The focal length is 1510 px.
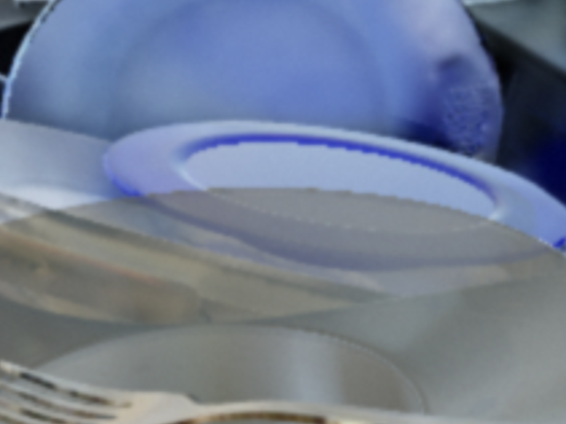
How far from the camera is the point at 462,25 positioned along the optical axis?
701 mm

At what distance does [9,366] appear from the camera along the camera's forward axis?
0.398m

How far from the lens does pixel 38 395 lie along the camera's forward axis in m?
0.387

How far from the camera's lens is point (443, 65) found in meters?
0.717

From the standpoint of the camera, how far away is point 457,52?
711 mm

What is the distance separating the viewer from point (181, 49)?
72.8cm

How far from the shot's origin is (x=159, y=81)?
737mm

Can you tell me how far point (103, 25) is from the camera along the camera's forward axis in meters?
0.693
